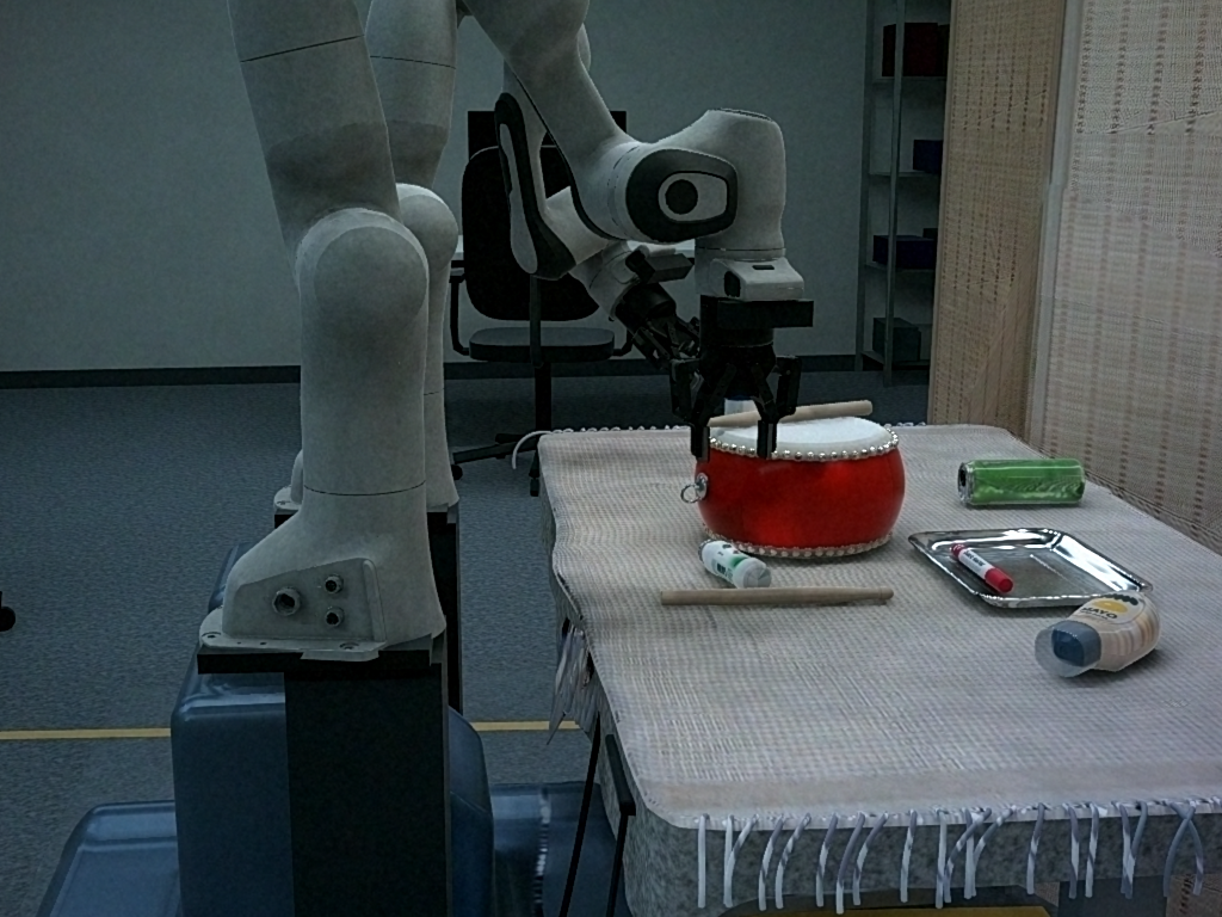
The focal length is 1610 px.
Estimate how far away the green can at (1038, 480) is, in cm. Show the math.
Actual size ≈ 15.6 cm
Endpoints: (957, 482), (1085, 480)
Apparent size = √((1085 - 957)² + (482 - 480)²) = 128 px
Depth = focal length × actual size / apparent size = 1610 × 15.6 / 128 = 196.2 cm
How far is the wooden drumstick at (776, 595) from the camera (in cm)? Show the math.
Actual size ≈ 23.5 cm
Endpoints: (660, 598), (893, 593)
Apparent size = √((893 - 660)² + (598 - 593)²) = 233 px
Depth = focal length × actual size / apparent size = 1610 × 23.5 / 233 = 162.4 cm
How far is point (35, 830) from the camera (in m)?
2.798
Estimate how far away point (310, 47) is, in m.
1.395
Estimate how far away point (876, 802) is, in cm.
114.9
